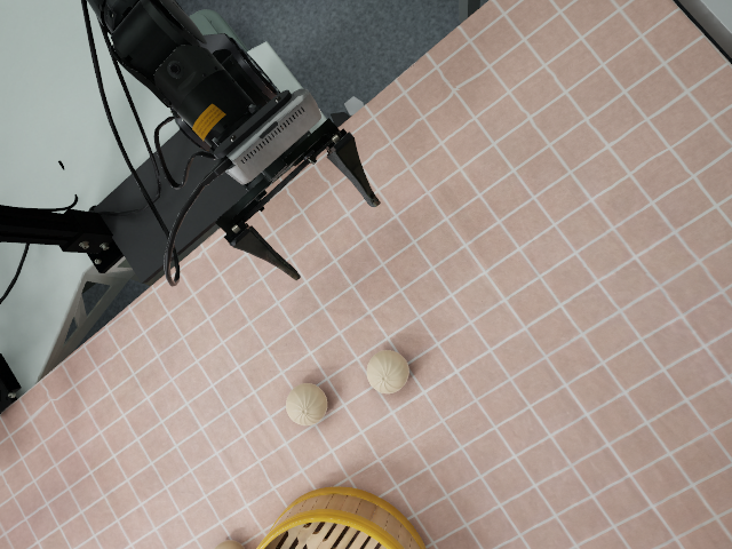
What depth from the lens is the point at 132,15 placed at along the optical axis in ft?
1.174

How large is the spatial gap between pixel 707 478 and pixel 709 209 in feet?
0.949

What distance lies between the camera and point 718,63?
47.1 centimetres

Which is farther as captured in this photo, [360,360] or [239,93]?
[360,360]

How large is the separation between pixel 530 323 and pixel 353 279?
0.708ft

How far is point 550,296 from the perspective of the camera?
1.669ft

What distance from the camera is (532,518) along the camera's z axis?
0.515 meters

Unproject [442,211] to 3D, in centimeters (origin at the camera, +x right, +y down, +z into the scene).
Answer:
(9.2, -7.6, 53.3)

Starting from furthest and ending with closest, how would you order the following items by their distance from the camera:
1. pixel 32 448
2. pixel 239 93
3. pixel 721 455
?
1. pixel 32 448
2. pixel 721 455
3. pixel 239 93

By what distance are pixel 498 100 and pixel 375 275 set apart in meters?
0.252

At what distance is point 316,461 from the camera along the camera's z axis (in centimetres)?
56.8

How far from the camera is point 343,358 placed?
56.1cm

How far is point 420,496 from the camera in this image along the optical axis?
542 millimetres

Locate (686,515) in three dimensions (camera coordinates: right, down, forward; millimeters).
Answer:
(349, 262, 481)

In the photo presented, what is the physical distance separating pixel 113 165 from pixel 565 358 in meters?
0.671

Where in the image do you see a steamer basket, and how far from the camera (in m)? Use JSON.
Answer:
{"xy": [380, 520], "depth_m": 0.511}

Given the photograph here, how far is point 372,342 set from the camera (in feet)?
1.815

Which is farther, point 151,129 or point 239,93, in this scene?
point 151,129
